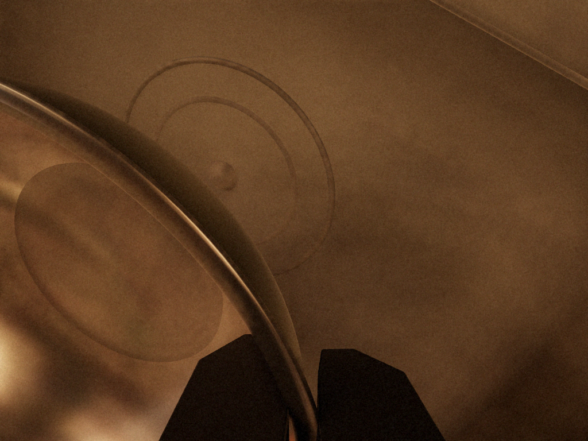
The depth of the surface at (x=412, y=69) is 0.129 m.
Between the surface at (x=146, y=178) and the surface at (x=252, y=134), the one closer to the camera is the surface at (x=146, y=178).
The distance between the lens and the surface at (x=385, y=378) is 0.084 m.
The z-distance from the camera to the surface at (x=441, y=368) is 0.163 m.
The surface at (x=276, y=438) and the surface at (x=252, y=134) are 0.092 m apart.
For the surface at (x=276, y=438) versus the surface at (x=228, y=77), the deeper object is the surface at (x=228, y=77).
